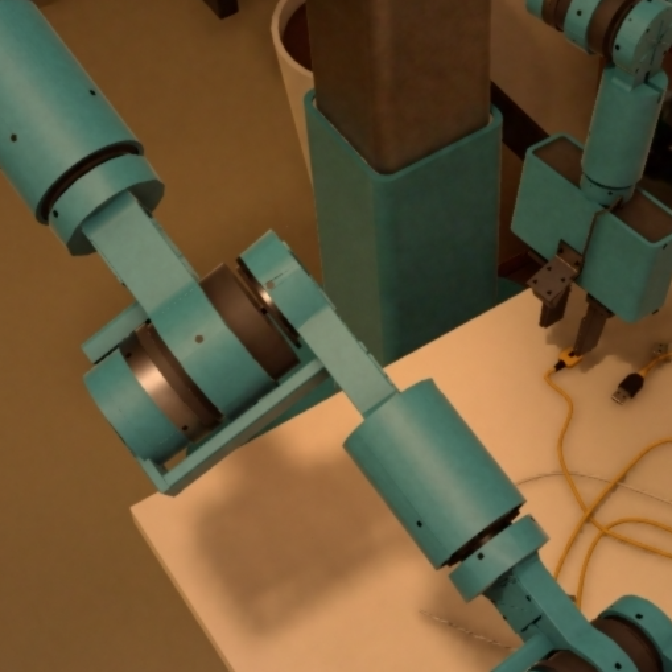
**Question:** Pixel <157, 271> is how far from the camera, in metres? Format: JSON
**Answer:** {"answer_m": 0.95}

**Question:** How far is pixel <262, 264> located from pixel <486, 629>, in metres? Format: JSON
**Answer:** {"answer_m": 0.43}

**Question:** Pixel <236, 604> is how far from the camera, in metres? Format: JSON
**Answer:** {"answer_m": 1.25}

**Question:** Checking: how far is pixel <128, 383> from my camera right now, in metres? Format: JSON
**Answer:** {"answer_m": 0.93}

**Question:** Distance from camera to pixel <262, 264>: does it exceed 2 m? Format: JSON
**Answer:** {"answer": false}

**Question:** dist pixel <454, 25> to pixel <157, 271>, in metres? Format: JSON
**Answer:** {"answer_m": 0.48}

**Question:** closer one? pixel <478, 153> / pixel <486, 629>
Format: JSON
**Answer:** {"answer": "pixel <486, 629>"}

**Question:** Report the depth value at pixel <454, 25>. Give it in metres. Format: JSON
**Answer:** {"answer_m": 1.31}

